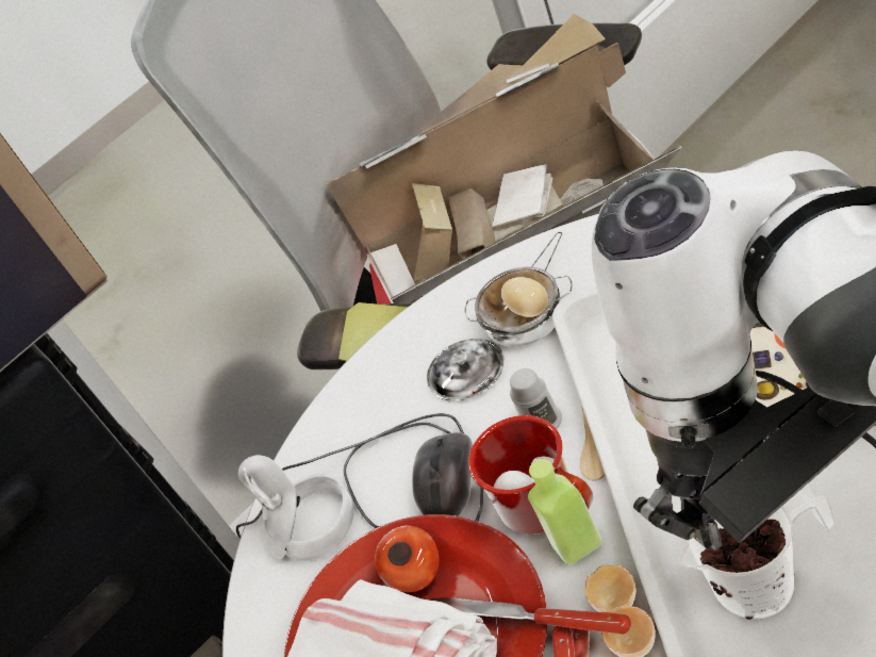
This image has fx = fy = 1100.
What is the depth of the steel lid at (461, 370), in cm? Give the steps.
Actual span: about 9.2 cm
Edge pixels: (429, 387), (501, 351)
Span in pixels = sqrt((501 - 429)^2 + (387 - 351)^2) = 80 px
Distance from the camera = focal length * actual span / span in pixels = 1100 * 9.2 / 80 = 126.5 cm
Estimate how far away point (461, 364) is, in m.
1.236
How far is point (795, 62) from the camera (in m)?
2.553
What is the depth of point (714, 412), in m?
0.720
